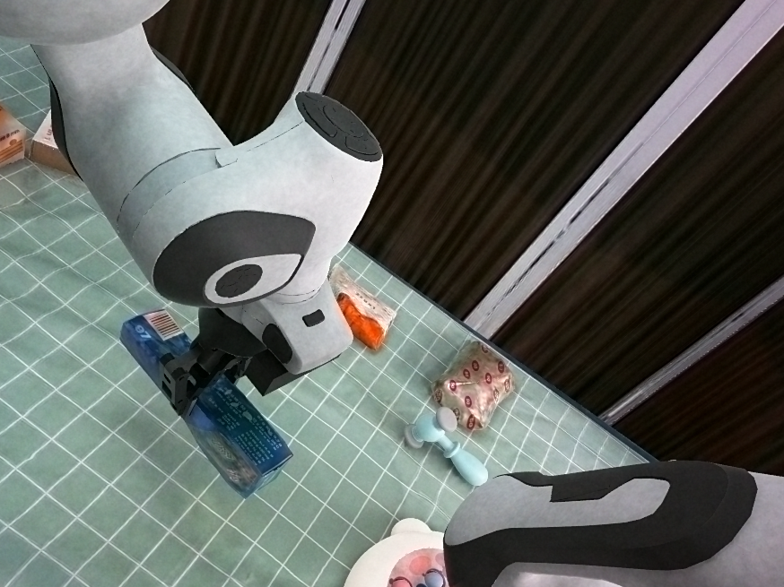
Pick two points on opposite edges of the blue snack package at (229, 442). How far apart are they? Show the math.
True span: about 6.8 cm
Opposite edges: (208, 459), (263, 415)
Span in pixels = sqrt((263 - 208)^2 + (459 - 415)^2) = 70 px
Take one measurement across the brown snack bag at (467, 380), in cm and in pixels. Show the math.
True span: about 9.1 cm
Opposite edges: (450, 364), (496, 406)
Span in pixels = sqrt((496 - 450)^2 + (406 - 364)^2) = 62 px
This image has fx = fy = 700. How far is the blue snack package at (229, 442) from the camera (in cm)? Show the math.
Distance = focal length * true span / span in pixels = 700 * 6.8 / 70 = 68.0 cm
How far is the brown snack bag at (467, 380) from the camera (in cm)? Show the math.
Distance = focal length * true span / span in pixels = 700 * 9.1 / 62 = 102.7 cm
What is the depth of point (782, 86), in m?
0.919
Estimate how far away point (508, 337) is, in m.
1.290
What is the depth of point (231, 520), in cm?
75.6
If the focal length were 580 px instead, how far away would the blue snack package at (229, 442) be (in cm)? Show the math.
Distance = focal length * true span / span in pixels = 580 * 6.8 / 70 = 56.3 cm
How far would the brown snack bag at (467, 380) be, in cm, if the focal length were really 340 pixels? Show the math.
Distance = focal length * true span / span in pixels = 340 * 9.1 / 62 = 49.9 cm
